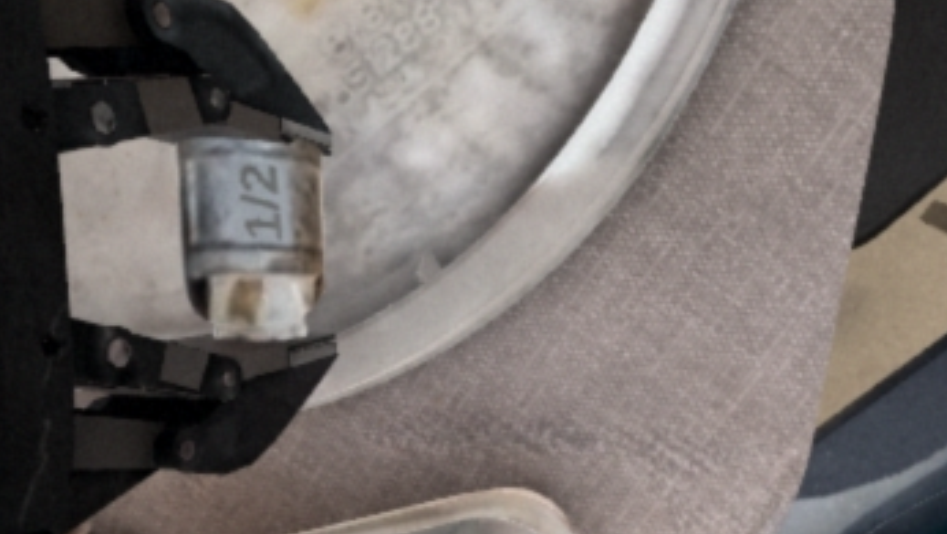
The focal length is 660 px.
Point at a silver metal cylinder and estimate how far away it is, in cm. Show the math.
Location: (225, 253)
Endpoints: (248, 140), (253, 342)
Size in pixels = sqrt((253 - 248)^2 + (342 - 140)^2) = 202 px
True size: about 4.3 cm
Depth = focal length * true size / size in pixels = 660 * 4.3 / 202 = 14.0 cm
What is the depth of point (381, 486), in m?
0.23
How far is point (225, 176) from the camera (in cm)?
13.5
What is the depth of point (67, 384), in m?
0.07
